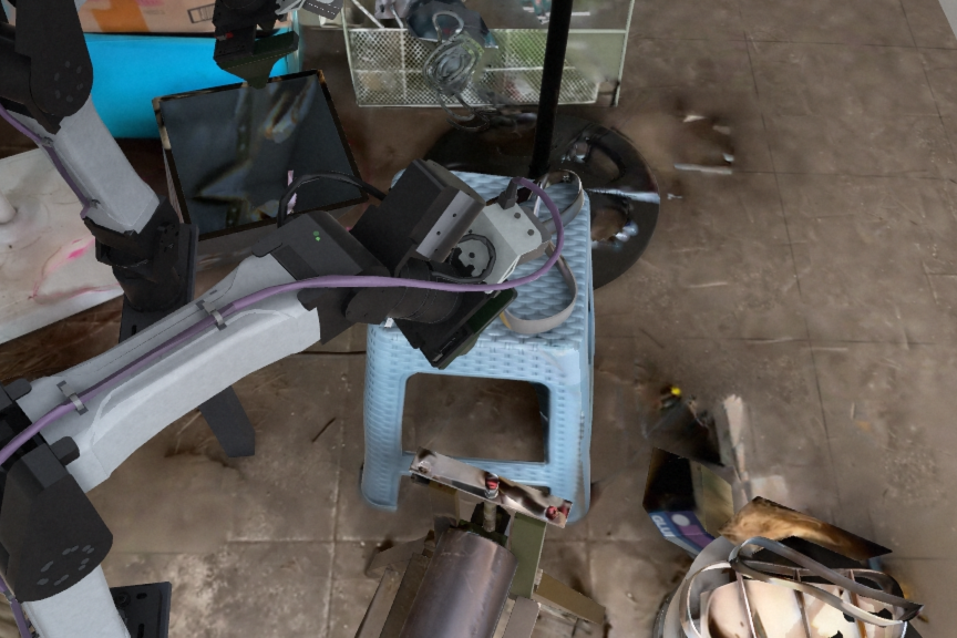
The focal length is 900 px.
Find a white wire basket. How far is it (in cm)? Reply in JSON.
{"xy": [393, 81], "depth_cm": 188.2}
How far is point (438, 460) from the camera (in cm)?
87.4
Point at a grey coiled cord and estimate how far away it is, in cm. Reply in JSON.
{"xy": [460, 68], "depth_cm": 163.0}
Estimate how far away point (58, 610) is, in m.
0.646
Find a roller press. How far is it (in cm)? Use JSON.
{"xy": [443, 596], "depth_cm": 89.7}
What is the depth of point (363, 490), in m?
1.462
